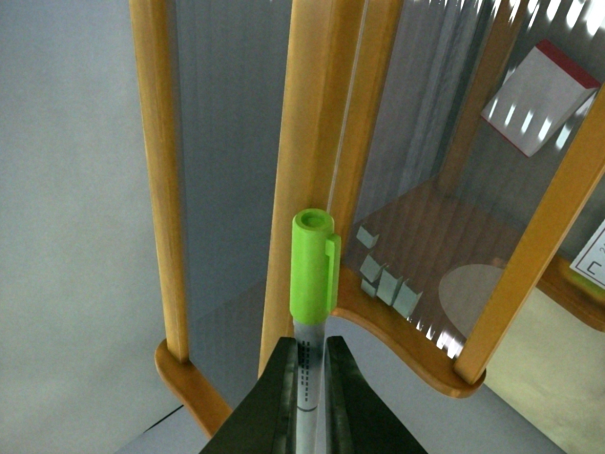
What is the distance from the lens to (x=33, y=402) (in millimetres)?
418

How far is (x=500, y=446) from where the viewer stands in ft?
1.887

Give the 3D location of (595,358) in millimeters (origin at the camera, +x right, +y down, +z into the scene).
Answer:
(248, 111, 499)

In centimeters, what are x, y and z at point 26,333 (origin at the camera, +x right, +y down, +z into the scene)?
(-17.5, 6.8, 37.4)

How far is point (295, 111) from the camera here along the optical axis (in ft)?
0.547

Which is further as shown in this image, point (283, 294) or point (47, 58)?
point (47, 58)

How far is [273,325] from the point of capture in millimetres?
239

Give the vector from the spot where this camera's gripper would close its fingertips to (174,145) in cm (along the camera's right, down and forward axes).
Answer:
(-5.7, -8.4, 4.7)

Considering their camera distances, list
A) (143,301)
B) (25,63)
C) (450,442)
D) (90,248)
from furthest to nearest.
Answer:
(450,442)
(143,301)
(90,248)
(25,63)

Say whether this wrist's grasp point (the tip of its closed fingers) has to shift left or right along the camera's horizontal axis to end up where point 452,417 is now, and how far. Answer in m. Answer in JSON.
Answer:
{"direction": "right", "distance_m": 0.148}

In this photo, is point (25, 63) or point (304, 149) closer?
point (304, 149)

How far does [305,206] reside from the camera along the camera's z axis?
0.185 metres

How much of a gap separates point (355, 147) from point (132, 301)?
19.9 centimetres

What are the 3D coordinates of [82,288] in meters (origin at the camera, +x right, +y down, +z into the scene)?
(-0.144, 0.040, 0.386)

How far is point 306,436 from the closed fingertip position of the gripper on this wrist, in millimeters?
39

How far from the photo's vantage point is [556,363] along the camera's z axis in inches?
21.04

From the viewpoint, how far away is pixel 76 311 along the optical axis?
1.294ft

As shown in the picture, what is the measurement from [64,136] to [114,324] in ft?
0.555

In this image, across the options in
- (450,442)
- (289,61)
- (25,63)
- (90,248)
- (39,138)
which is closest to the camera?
(289,61)

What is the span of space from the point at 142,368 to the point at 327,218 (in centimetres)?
37.1

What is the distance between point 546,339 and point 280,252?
15.95 inches

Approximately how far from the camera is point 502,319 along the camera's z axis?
33.2 cm

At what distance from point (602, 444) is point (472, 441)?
4.49 inches

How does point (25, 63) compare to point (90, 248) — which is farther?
point (90, 248)

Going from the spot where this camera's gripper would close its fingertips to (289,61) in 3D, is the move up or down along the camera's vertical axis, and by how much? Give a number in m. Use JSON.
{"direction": "up", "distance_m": 0.094}

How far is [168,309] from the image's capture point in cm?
33.8

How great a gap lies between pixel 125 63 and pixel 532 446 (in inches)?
20.25
